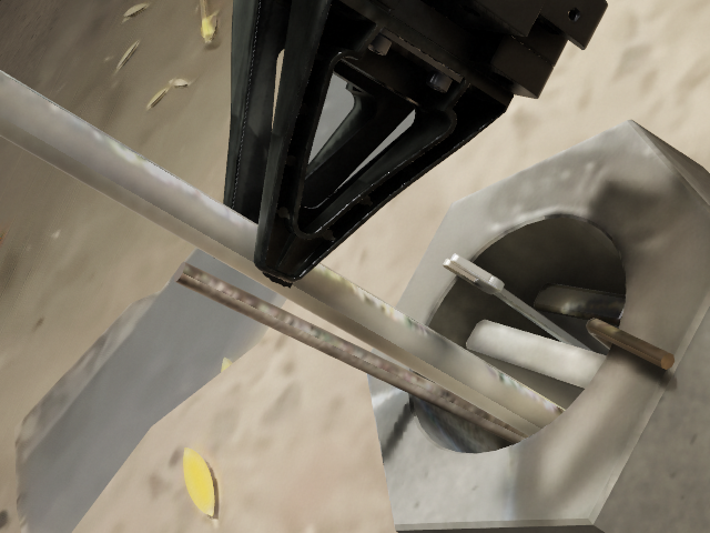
Operator: which is nearer, point (453,499) or point (393,86)
Reply in plain English.
Robot: Point (393,86) is the nearer one.
Operator: Could you estimate how far the long rod @ (335,344) is from the camera? Reply in plain English.
Robot: Estimated at 16.1 in.
Operator: Could you estimate how far point (254,20) is from the camera? Reply in plain English.
Robot: Around 12.6 in.
Operator: What's the z-distance of point (535,252) from the camera? Reply in plain English.
Robot: Close to 17.7 in.
Operator: Work out how far point (115,343) is from the camera's viewpoint. Reply in plain English.
Robot: That's 50.2 in.
Operator: Which one is more in the foreground, point (321,221) or point (436,424)? Reply in plain English.
Robot: Point (321,221) is closer.
Operator: Length of the straight line joining the long rod @ (335,344) and point (453,499)? Reply in plain English.
Robot: 2.6 in or so.
